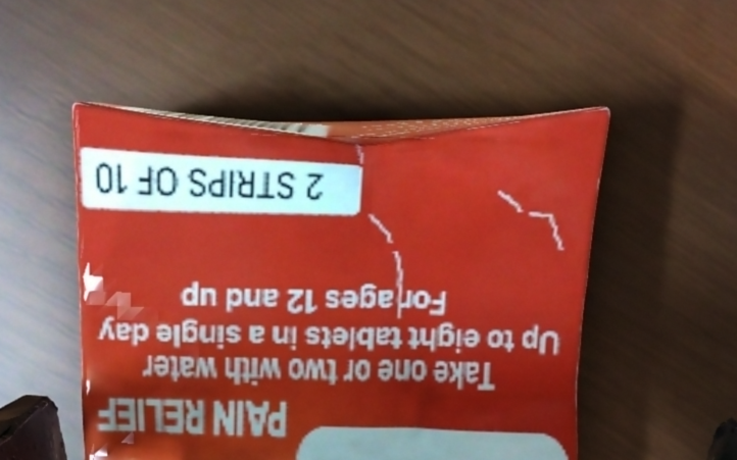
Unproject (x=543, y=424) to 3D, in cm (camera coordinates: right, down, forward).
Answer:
(2.3, 2.6, 9.1)

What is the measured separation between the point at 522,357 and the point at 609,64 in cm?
5.7

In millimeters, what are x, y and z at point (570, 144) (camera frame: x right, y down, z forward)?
(26, -11, 88)

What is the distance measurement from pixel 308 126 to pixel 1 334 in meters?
0.073

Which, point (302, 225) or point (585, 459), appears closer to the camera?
point (302, 225)

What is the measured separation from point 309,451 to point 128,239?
3.7 cm

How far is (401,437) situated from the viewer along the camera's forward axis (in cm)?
9.1

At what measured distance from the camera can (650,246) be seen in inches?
4.79

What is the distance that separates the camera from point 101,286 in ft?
0.291

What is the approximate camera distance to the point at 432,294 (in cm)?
9.0

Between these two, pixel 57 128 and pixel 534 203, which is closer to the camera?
pixel 534 203

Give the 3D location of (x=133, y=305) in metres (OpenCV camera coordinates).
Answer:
(-0.031, 0.010, 0.089)

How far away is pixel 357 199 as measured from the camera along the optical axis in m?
0.090

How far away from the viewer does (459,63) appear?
0.118m

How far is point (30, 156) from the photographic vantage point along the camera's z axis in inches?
4.76

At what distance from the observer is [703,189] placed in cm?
12.0

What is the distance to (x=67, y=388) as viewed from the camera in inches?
4.96

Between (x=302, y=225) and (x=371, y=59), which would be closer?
(x=302, y=225)

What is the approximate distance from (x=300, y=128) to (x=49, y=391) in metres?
0.073

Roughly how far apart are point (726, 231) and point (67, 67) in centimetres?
11.9
